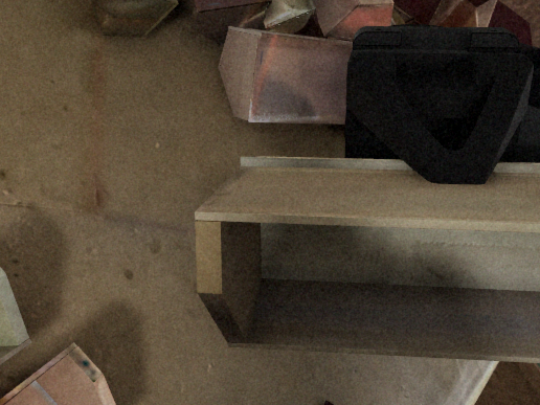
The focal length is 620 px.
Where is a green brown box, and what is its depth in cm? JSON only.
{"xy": [122, 10], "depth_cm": 40.5}
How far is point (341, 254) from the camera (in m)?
0.208
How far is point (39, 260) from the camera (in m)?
0.343
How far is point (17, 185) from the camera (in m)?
0.351
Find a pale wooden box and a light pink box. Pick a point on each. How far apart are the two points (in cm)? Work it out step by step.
Pale wooden box: at (476, 246), depth ≈ 20.3 cm
Light pink box: at (286, 89), depth ≈ 45.7 cm
Gap across the image ≈ 13.6 cm
Depth gap = 45.7 − 20.3 = 25.4 cm
Straight-line distance = √(gap across the image² + depth gap²) = √(13.6² + 25.4²) = 28.8 cm
